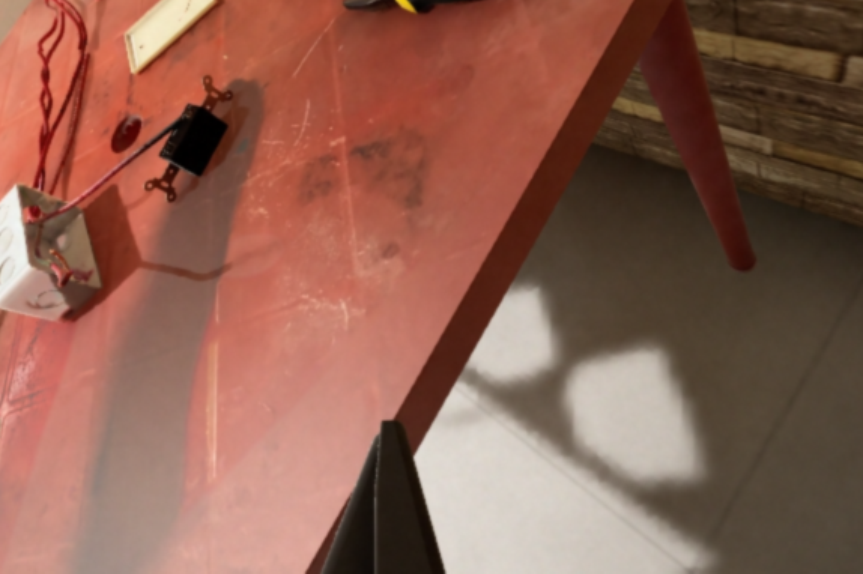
the spot at pixel [493, 295] left-right relation to gripper ... Right.
gripper advance to level with the spot at pixel [493, 295] ... 8.2 inches.
